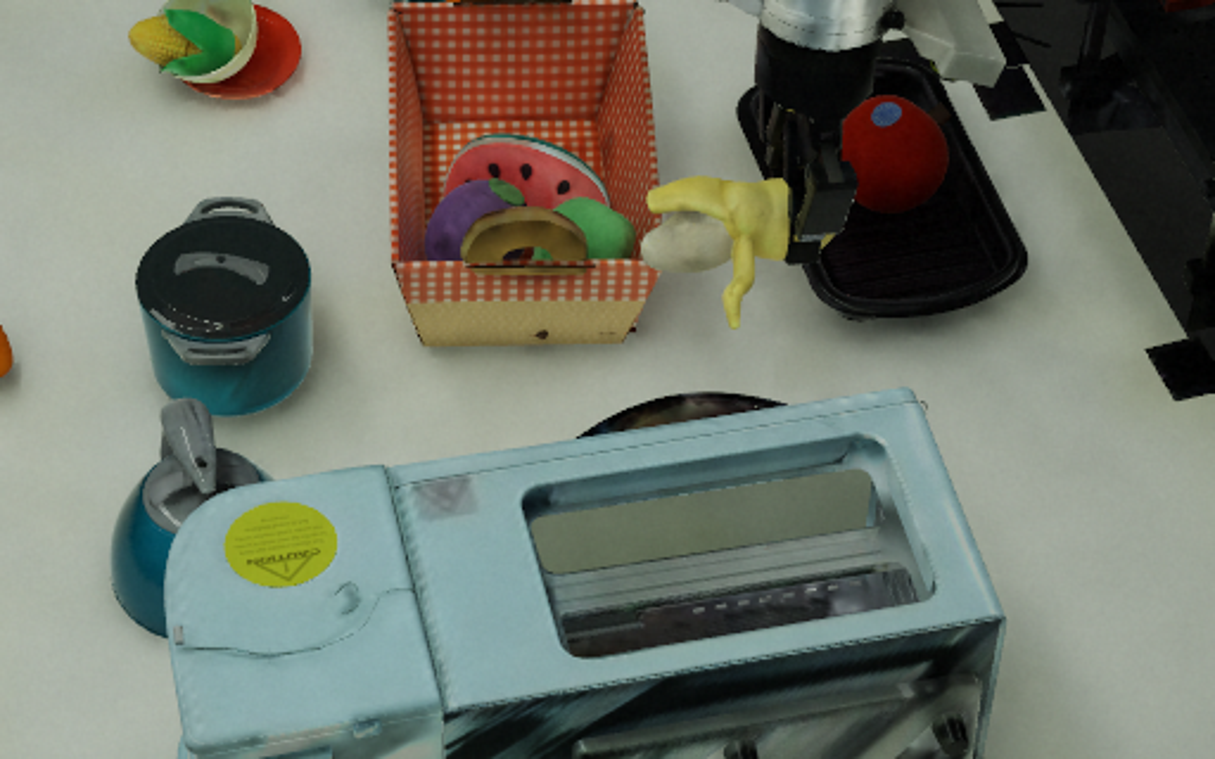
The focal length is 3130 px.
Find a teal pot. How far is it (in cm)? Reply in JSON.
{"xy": [191, 366], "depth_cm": 202.9}
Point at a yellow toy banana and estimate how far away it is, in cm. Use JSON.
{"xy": [739, 231], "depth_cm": 197.4}
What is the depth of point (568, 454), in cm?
179.0
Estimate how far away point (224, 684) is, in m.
1.664
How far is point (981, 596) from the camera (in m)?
1.720
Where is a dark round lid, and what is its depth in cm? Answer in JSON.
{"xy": [217, 290], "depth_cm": 202.5}
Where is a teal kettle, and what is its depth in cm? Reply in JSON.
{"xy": [181, 421], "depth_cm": 189.6}
